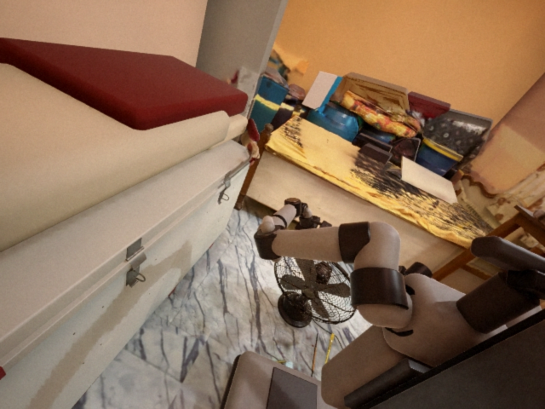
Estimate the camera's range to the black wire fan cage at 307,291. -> Around 1.187 m.
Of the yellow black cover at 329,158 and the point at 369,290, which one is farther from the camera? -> The yellow black cover at 329,158.
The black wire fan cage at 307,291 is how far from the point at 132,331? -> Around 0.779 m.
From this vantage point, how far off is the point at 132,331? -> Around 0.962 m.
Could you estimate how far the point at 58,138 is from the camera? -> Around 0.554 m.
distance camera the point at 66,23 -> Around 1.251 m.
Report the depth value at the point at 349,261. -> Around 0.493 m.
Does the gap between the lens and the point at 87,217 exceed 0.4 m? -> Yes.
